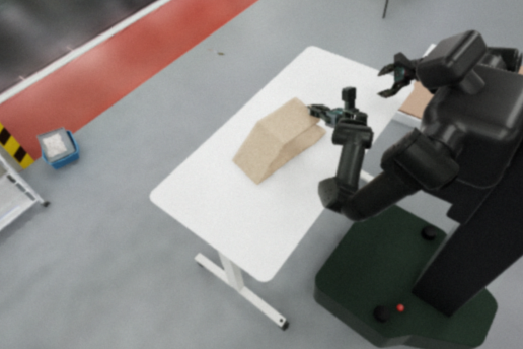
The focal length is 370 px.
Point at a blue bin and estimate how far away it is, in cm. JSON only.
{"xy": [65, 144], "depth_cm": 267.8}
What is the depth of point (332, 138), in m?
1.247
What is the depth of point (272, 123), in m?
1.474
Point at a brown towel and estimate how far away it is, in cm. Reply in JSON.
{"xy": [278, 145], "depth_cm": 141.9}
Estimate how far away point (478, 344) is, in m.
1.504
